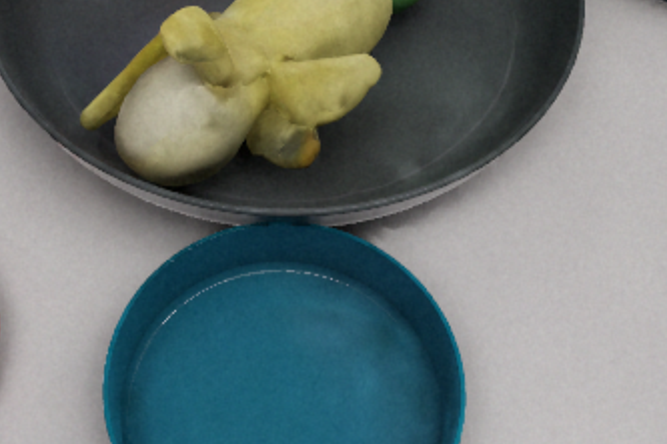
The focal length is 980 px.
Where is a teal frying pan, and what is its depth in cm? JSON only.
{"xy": [333, 363], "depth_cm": 33.5}
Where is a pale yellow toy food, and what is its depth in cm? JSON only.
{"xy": [281, 35], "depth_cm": 35.4}
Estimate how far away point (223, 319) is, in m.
0.345
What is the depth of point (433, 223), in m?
0.375
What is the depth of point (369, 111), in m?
0.401
